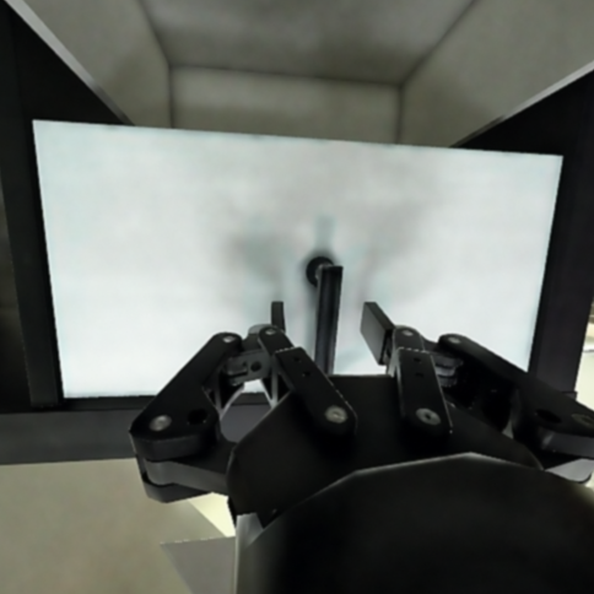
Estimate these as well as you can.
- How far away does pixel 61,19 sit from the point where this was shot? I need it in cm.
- 14.4 cm
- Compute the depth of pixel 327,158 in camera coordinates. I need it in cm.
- 17.3 cm
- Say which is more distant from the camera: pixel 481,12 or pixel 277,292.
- Pixel 481,12
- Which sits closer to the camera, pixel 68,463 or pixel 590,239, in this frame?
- Pixel 590,239
